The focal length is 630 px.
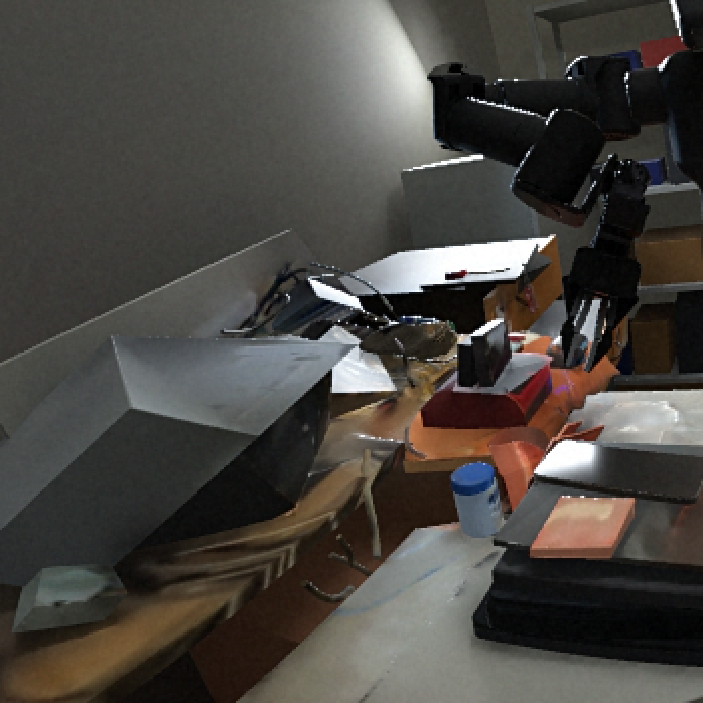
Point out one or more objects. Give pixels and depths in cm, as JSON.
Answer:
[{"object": "laptop", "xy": [617, 623], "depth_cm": 42.9}, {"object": "black phone", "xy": [629, 476], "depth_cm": 52.3}, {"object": "salmon-pink rectangular block", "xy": [581, 516], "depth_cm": 47.9}]

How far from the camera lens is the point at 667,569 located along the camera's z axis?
428 mm

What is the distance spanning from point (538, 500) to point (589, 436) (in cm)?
17.8

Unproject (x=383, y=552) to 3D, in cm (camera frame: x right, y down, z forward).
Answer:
(4.3, 28.6, 85.7)

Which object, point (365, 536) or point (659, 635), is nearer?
point (659, 635)

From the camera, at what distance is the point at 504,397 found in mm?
769

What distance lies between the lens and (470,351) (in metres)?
0.811

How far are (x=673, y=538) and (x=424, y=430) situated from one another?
1.415 feet

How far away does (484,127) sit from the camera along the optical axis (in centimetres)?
76.2

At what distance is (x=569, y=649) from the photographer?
459mm

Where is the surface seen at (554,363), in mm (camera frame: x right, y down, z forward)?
(307, 24, 921)

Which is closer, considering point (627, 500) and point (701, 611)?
point (701, 611)

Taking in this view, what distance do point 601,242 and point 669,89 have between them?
404 millimetres

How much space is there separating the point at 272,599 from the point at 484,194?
1459 mm

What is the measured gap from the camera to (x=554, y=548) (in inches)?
17.98

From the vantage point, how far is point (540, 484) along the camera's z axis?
0.565 m

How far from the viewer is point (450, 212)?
77.69 inches

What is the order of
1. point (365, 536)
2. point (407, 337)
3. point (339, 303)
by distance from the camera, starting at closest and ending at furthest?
1. point (365, 536)
2. point (407, 337)
3. point (339, 303)
